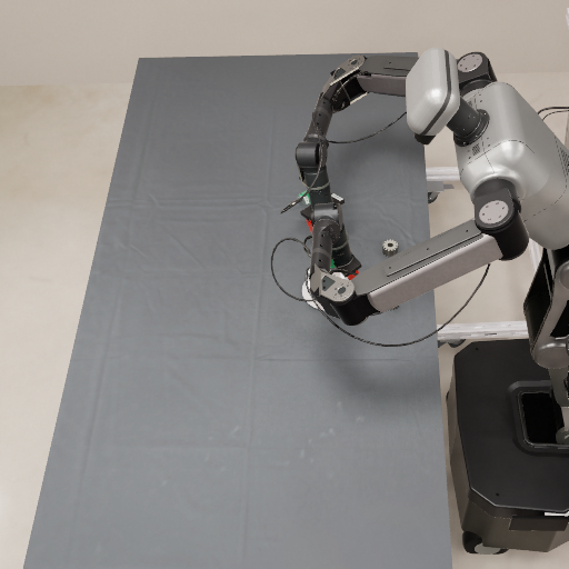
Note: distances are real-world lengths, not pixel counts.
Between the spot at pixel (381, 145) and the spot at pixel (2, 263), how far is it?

5.8 ft

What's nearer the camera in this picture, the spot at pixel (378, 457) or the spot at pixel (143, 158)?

The spot at pixel (378, 457)

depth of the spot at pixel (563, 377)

9.0 ft

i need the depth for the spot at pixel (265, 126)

9.9 ft

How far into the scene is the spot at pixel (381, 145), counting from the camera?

9.7 ft

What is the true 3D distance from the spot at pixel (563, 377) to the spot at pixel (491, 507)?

1.4 ft

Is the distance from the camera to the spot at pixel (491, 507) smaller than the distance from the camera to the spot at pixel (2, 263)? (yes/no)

Yes

